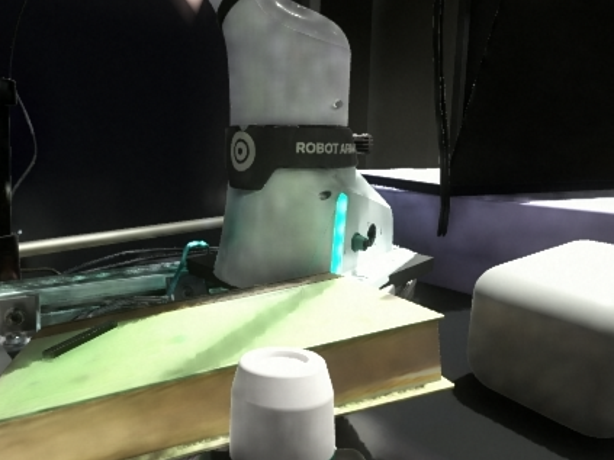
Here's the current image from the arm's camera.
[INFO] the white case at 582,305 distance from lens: 28.8cm.
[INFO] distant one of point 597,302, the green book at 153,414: Point 597,302.
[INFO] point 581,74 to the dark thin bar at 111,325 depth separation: 28.4cm.
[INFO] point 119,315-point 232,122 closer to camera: Point 119,315.
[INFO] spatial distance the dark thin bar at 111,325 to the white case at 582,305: 28.9cm.
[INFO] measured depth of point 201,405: 18.5cm.
